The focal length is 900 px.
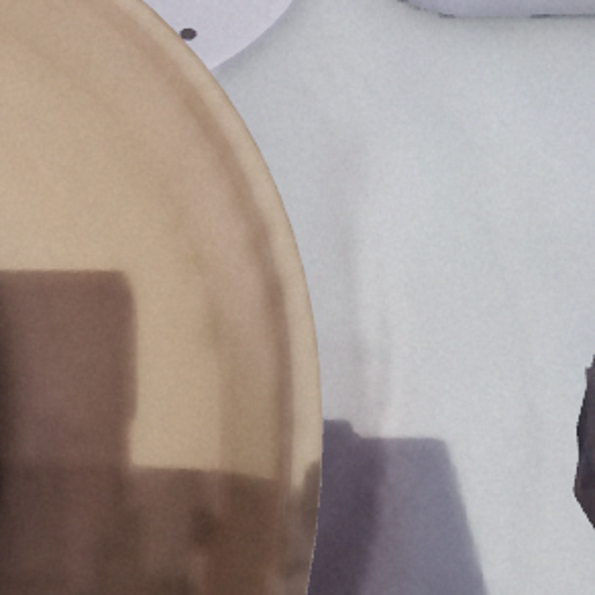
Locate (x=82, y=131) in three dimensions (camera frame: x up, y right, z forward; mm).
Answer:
(33, -43, 177)

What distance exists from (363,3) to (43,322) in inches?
6.43

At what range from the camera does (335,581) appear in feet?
0.589

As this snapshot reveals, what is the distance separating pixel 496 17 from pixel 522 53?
0.054 feet

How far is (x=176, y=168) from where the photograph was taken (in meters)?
0.166

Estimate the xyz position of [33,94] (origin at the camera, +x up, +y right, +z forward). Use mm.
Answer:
(41, -54, 182)

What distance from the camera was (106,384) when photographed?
15.1 cm

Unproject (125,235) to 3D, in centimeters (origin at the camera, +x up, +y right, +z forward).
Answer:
(1.2, -3.2, 16.6)

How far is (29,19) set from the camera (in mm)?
185

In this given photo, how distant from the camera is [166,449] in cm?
14.3

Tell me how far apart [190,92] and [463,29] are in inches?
5.30

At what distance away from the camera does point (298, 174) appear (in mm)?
236

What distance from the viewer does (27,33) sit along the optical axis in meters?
0.185

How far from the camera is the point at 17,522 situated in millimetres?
137

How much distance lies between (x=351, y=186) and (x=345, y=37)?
0.056 meters

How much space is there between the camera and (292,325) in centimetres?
13.4

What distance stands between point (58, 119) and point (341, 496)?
9.7cm
